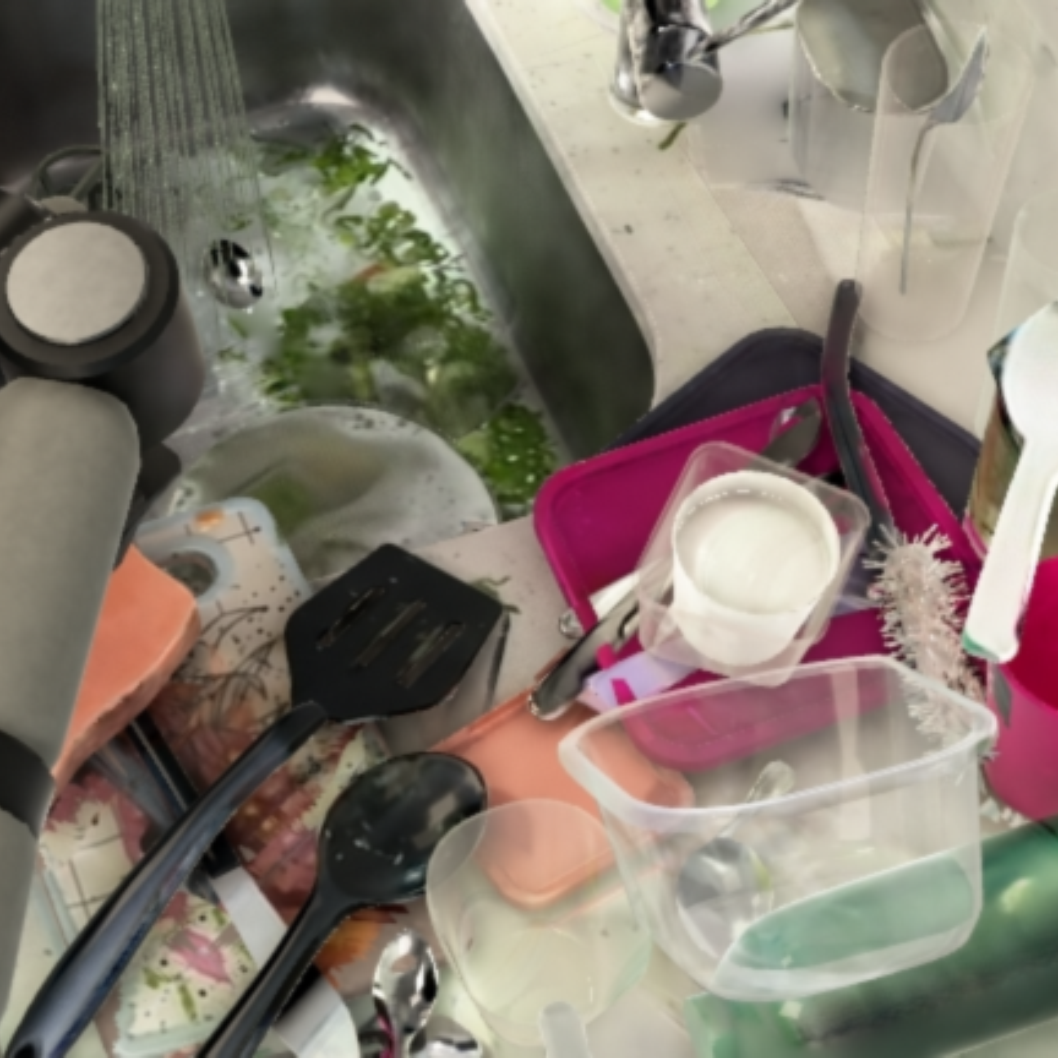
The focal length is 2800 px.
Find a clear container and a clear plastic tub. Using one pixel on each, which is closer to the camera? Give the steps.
Clear container: at (912, 228), depth ≈ 127.2 cm
Clear plastic tub: at (887, 814), depth ≈ 102.2 cm
Comparison: 102.2 < 127.2
Closer to the camera: clear plastic tub
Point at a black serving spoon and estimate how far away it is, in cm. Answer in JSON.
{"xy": [390, 799], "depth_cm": 119.1}
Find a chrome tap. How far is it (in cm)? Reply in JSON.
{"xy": [684, 89], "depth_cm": 134.7}
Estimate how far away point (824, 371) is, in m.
1.30
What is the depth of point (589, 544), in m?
1.26
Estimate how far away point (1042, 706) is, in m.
1.10
